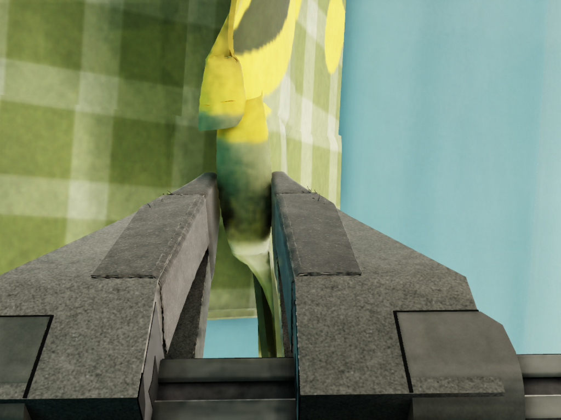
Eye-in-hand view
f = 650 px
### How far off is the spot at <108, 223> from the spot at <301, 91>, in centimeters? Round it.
That's roughly 9 centimeters.

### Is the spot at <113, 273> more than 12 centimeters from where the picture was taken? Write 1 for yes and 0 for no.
0

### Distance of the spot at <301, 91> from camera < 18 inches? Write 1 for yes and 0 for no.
1

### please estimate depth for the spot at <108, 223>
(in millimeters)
244 millimeters or so.

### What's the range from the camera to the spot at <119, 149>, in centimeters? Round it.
Its depth is about 25 centimeters.

